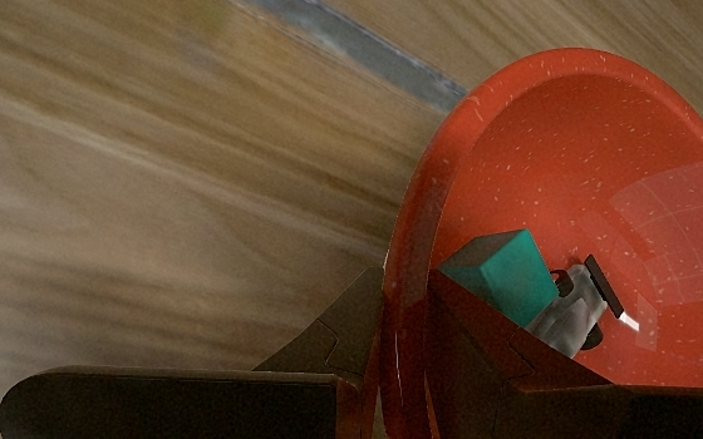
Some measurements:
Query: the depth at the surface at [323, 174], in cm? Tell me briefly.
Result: The estimated depth of the surface at [323, 174] from the camera is 17.1 cm.
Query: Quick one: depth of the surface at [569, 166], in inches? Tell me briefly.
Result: The depth of the surface at [569, 166] is 6.7 in.
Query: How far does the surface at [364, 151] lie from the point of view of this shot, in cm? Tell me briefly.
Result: From the viewpoint of this photo, the surface at [364, 151] is 18.1 cm away.
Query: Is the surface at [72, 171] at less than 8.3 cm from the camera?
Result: nope
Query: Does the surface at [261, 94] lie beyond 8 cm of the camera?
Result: yep
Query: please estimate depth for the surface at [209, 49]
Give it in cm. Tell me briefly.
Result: The surface at [209, 49] has a depth from the camera of 15.9 cm.
